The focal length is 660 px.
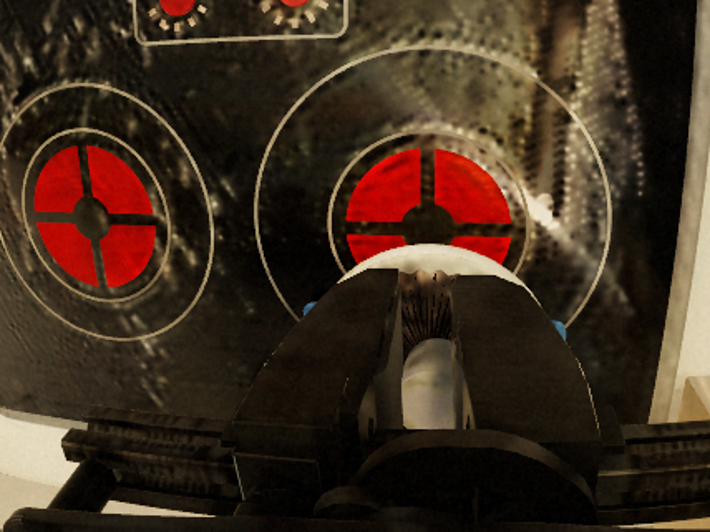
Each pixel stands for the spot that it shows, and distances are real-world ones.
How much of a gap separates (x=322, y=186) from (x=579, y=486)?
5.65 inches

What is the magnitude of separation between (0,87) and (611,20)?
0.654 ft

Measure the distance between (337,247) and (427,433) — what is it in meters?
0.138

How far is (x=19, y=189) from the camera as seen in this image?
215 millimetres

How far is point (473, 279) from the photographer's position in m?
0.113

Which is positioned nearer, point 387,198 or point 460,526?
point 460,526

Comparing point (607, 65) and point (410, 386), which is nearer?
point (410, 386)

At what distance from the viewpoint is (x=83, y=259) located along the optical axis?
0.220 meters

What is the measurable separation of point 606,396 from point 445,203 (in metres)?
0.087

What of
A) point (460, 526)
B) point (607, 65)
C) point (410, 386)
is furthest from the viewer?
point (607, 65)

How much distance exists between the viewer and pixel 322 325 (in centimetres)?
9.8

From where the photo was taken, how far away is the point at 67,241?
21.9cm

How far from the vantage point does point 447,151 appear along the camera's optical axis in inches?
7.29

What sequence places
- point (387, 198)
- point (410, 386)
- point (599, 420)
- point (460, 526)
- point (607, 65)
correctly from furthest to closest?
point (387, 198)
point (607, 65)
point (410, 386)
point (599, 420)
point (460, 526)

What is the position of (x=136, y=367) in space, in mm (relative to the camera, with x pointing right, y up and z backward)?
(-81, -38, -233)

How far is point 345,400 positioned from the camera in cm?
8.1

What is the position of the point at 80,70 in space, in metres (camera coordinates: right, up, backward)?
(-0.091, 0.060, -0.195)

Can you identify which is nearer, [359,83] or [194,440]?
[194,440]

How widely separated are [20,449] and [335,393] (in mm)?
254

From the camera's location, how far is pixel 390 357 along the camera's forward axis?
94 mm

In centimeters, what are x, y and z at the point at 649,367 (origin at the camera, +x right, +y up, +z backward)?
(9.6, -3.5, -20.1)

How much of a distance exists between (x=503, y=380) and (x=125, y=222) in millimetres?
165

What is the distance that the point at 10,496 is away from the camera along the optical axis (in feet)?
0.875
